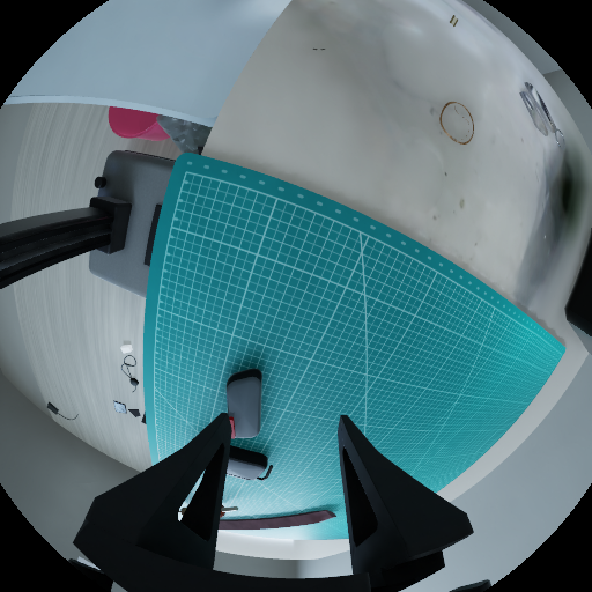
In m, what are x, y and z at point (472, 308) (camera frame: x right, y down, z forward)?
(0.122, 0.008, 0.136)

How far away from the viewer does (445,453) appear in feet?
0.686

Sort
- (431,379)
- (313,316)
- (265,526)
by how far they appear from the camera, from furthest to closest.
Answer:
(265,526) > (431,379) > (313,316)

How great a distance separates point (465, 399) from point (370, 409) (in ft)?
0.330

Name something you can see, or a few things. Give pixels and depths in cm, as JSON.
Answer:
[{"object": "long maroon bar", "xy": [312, 519], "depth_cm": 24.2}, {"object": "black rounded case", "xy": [242, 459], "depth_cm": 17.0}]

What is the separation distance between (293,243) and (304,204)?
21 millimetres

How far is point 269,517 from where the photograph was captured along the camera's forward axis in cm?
26.0

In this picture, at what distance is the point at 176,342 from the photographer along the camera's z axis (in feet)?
0.459

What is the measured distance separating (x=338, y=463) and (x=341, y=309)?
0.169 metres

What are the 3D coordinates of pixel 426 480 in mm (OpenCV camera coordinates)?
(185, 262, 237)

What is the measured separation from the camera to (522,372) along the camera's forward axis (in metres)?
0.168

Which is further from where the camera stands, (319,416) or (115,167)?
(115,167)

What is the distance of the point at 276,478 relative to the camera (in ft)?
0.673

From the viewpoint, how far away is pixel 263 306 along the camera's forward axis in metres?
0.132

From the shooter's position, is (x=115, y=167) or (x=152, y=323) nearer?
(x=152, y=323)

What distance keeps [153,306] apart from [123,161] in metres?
0.755

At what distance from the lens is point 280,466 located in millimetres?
195

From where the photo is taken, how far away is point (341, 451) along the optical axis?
93mm
